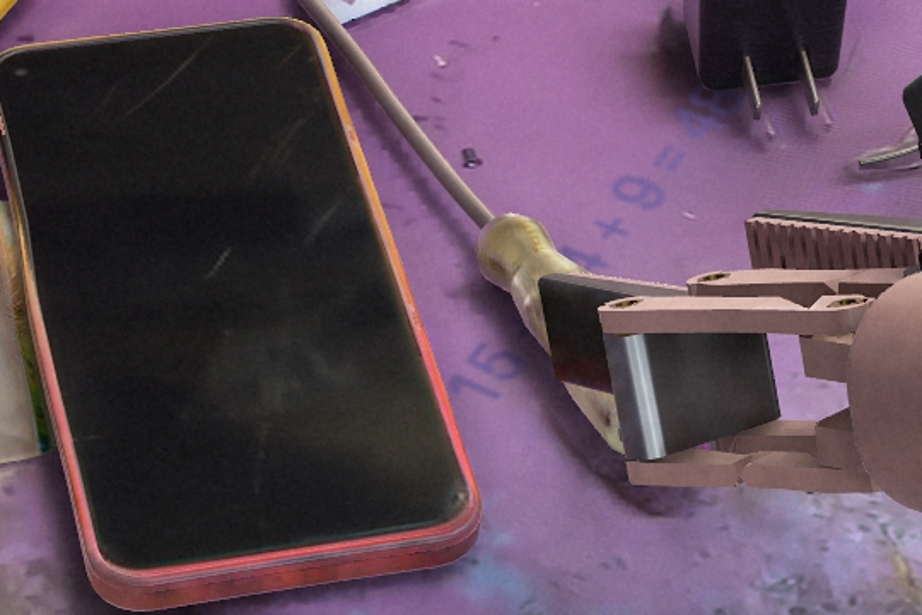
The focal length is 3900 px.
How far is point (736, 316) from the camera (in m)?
0.651
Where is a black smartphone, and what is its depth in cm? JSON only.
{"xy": [297, 359], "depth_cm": 79.2}
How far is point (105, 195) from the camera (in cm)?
82.8
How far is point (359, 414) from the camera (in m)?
0.780
